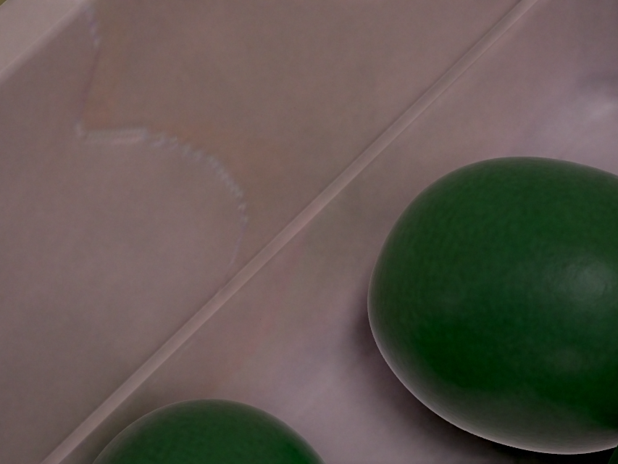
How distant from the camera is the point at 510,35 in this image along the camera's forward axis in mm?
529

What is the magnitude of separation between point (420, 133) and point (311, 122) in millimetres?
39

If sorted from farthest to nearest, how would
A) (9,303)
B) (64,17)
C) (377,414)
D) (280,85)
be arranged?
1. (377,414)
2. (280,85)
3. (9,303)
4. (64,17)

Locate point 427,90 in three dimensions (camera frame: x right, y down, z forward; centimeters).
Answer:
(2.4, -2.8, 51.7)

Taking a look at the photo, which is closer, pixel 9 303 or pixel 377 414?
pixel 9 303

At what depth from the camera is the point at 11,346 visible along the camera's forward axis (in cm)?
44.6

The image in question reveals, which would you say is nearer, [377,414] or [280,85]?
[280,85]

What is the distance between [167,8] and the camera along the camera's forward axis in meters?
0.430

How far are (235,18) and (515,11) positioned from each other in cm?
9.8

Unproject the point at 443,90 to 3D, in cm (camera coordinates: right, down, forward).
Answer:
(2.7, -2.8, 51.9)

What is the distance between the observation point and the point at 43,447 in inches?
18.64

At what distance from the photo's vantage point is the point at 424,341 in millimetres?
489

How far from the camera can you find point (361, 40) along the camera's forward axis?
48.5cm

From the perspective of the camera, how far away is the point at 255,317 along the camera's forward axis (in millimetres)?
506

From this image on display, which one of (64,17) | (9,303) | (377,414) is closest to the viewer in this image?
(64,17)

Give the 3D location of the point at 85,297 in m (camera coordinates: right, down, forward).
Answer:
(-0.040, 0.012, 0.457)

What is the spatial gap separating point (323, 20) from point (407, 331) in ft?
0.208

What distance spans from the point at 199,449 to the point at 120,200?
0.048 metres

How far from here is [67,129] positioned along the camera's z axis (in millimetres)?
425

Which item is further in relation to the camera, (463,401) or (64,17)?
(463,401)

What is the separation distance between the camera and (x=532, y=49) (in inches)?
21.21

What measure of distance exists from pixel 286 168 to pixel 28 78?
0.294ft

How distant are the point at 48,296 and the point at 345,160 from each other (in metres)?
0.083
